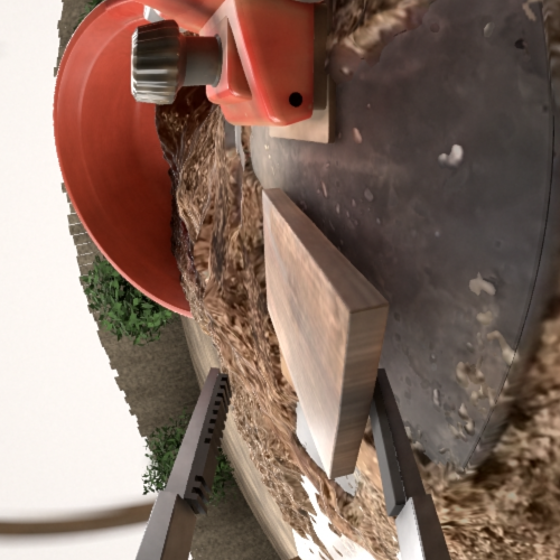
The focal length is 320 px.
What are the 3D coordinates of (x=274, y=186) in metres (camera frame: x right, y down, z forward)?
(-0.004, -0.067, 0.224)

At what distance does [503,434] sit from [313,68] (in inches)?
7.20

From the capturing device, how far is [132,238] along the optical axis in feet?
2.707

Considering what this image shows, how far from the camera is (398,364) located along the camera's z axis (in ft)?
0.480

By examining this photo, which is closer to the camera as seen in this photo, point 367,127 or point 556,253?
point 556,253

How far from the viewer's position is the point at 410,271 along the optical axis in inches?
4.94

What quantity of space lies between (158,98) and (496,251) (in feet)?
0.507

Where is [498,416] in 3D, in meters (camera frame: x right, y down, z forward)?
(0.083, 0.056, 0.097)

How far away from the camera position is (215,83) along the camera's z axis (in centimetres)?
13.7

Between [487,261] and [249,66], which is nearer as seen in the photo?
[487,261]

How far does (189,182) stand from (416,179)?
1.282 feet

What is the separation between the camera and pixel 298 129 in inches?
6.58

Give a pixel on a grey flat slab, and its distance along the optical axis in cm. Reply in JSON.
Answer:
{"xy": [498, 109], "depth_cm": 7.0}

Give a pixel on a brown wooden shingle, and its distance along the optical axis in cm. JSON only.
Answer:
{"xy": [318, 310], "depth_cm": 11.1}

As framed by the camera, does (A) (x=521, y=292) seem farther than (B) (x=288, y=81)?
No

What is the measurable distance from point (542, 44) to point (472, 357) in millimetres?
109

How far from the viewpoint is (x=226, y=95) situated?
135 millimetres

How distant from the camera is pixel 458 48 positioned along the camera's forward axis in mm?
73

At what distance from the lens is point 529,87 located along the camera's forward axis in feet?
0.191
